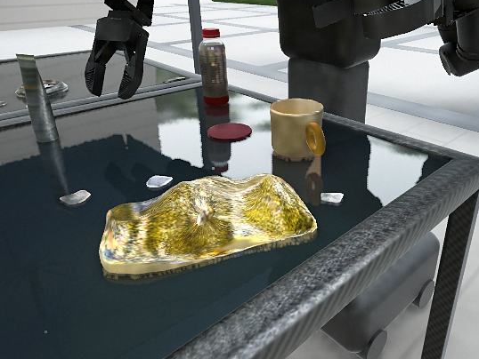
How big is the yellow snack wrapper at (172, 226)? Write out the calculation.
True span ≈ 24.0 cm
Edge pixels: (99, 246), (297, 194)
Span in pixels = sqrt((297 - 99)^2 + (246 - 194)^2) = 205 px
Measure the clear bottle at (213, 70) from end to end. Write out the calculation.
True span ≈ 15.2 cm
Edge pixels: (211, 38), (216, 105)
Span in pixels = sqrt((216 - 211)^2 + (105 - 38)^2) = 67 px
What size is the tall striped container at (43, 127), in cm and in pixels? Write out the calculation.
True span ≈ 15.8 cm
Edge pixels: (26, 54), (48, 141)
Span in pixels = sqrt((48 - 26)^2 + (141 - 54)^2) = 90 px
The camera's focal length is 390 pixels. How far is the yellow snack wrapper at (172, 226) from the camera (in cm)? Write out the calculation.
Distance = focal length * true span / span in pixels = 390 * 24.0 / 205 = 45.7 cm
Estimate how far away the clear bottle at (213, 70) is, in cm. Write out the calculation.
Distance = focal length * true span / span in pixels = 390 * 15.2 / 67 = 88.5 cm
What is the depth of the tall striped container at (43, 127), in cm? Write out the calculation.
Distance = focal length * true span / span in pixels = 390 * 15.8 / 90 = 68.5 cm
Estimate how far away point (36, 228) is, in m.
0.483
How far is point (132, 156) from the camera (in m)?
0.673
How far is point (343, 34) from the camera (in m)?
0.836
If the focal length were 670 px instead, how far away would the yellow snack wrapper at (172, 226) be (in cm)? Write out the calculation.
Distance = focal length * true span / span in pixels = 670 * 24.0 / 205 = 78.4 cm
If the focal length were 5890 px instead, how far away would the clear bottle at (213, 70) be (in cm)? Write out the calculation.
Distance = focal length * true span / span in pixels = 5890 * 15.2 / 67 = 1336.2 cm
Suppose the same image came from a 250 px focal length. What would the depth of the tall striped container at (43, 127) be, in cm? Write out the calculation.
Distance = focal length * true span / span in pixels = 250 * 15.8 / 90 = 43.9 cm
